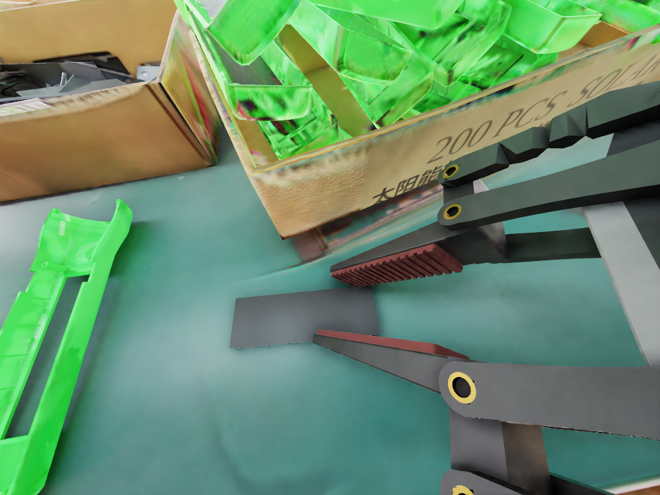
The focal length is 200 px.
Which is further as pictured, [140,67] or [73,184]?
[140,67]

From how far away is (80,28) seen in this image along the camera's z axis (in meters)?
0.237

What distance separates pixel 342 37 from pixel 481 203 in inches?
3.47

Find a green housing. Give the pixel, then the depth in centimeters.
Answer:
[58,256], 14.8 centimeters

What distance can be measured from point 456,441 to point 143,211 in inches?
10.04

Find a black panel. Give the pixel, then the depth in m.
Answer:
(266, 329), 0.128 m

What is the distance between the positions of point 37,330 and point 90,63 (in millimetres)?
336

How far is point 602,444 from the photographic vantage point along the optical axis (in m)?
0.100

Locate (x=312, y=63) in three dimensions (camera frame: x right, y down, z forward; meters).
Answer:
(-0.019, -0.208, 0.229)

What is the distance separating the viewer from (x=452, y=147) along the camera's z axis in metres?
0.131

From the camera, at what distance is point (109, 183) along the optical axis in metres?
0.200

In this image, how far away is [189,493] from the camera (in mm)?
99

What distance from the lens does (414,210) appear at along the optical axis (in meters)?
0.170

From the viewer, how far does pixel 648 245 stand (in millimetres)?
37

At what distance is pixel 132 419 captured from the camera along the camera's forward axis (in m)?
0.114

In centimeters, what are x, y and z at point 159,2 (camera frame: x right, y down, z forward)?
(-19.6, -28.2, 23.3)

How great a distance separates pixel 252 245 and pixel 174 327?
7.4 centimetres

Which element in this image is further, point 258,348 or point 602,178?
point 258,348

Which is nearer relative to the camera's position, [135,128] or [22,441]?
[22,441]
